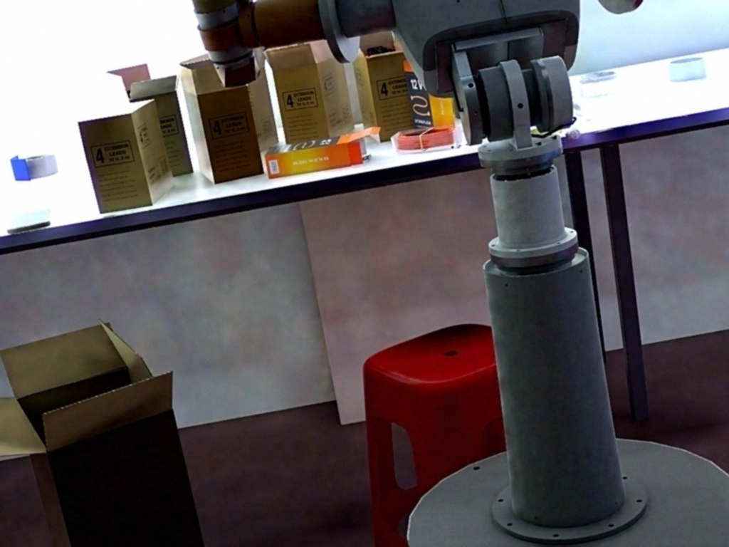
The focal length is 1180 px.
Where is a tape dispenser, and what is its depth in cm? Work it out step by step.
Pixel: (38, 165)
Edge pixels: (12, 169), (56, 158)
Size in the image = √((56 - 12)² + (169 - 158)²) = 45 px
Physical size ≈ 11.9 cm
Distance = focal length · physical size / size in the image = 1180 · 11.9 / 45 = 312.0 cm
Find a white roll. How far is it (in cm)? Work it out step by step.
Pixel: (612, 85)
Edge pixels: (576, 86), (625, 80)
Size in the image = √((625 - 576)² + (86 - 80)²) = 49 px
Physical size ≈ 11.8 cm
Distance = focal length · physical size / size in the image = 1180 · 11.8 / 49 = 284.2 cm
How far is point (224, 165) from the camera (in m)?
2.583
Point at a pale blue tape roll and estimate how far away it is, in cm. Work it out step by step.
Pixel: (682, 69)
Edge pixels: (667, 71), (706, 67)
Size in the image = √((706 - 667)² + (71 - 67)²) = 39 px
Physical size ≈ 9.2 cm
Distance = focal length · physical size / size in the image = 1180 · 9.2 / 39 = 278.4 cm
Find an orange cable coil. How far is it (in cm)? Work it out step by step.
Pixel: (430, 139)
Edge pixels: (392, 143), (461, 135)
Size in the image = √((461 - 392)² + (143 - 135)²) = 69 px
Physical size ≈ 15.2 cm
Distance = focal length · physical size / size in the image = 1180 · 15.2 / 69 = 259.9 cm
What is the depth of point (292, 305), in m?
3.453
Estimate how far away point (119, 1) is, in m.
3.209
